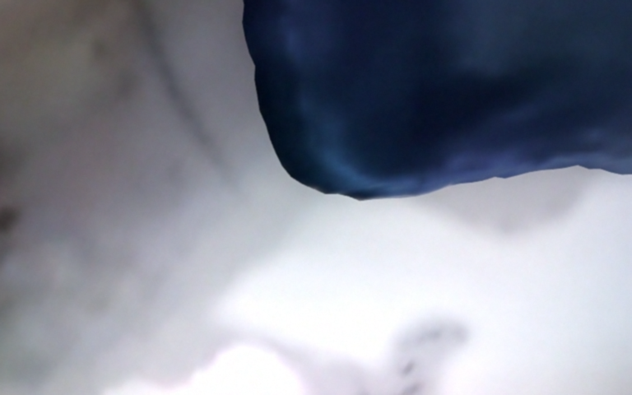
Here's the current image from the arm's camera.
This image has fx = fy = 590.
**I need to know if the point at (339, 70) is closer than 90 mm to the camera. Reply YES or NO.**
NO

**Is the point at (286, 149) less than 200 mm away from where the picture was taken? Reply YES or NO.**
YES

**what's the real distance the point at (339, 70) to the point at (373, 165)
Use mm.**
approx 22 mm

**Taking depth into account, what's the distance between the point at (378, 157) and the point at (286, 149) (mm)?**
It comes to 20 mm.

